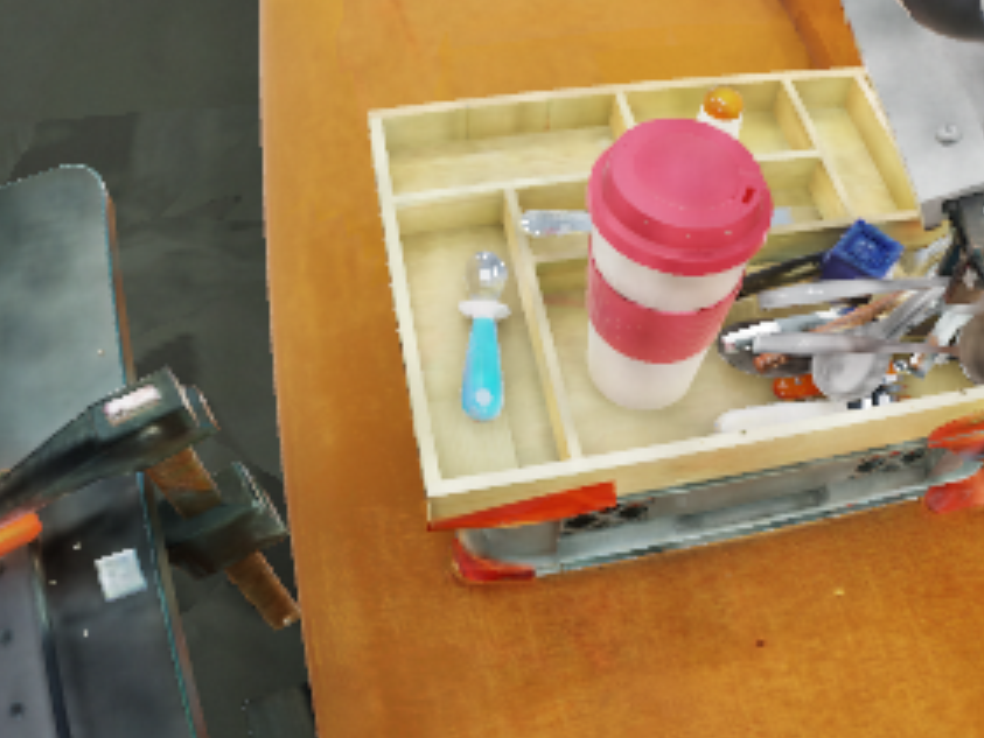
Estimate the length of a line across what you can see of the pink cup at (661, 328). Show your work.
Physical size ≈ 7.2 cm
Opposite edges: (588, 310), (713, 342)
Size in the image = √((713 − 588)² + (342 − 310)²) = 129 px
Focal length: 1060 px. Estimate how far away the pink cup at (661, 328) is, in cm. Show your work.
Depth = focal length × physical size / size in the image = 1060 × 7.2 / 129 = 59.2 cm
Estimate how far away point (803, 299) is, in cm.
60.2
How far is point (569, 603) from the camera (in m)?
0.699
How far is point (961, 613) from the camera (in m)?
0.713
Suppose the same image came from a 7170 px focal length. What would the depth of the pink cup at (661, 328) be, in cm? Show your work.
Depth = focal length × physical size / size in the image = 7170 × 7.2 / 129 = 400.2 cm
